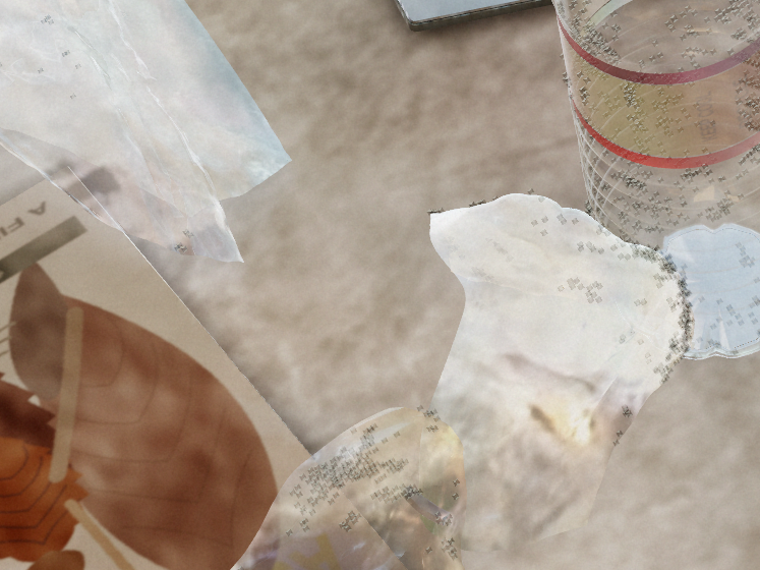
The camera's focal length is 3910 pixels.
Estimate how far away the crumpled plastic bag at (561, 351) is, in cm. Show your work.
Actual size ~ 9.2 cm
Edge pixels: (561, 206), (562, 532)
Apparent size = sqrt((562 - 561)**2 + (532 - 206)**2) = 326 px
Distance = focal length * actual size / apparent size = 3910 * 9.2 / 326 = 110.3 cm
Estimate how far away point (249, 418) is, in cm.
111.0
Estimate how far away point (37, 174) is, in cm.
118.1
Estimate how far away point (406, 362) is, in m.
1.123
